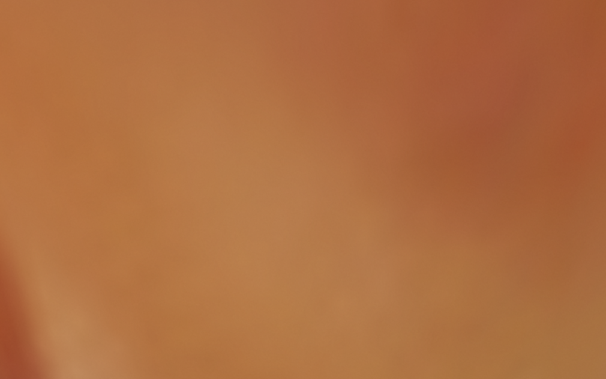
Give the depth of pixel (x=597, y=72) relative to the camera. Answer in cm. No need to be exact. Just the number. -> 3
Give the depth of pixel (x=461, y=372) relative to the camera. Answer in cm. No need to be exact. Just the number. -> 4
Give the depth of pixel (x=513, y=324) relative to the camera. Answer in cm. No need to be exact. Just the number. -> 4
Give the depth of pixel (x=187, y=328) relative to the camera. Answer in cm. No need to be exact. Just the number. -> 3
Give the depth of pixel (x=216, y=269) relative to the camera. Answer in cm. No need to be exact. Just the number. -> 3
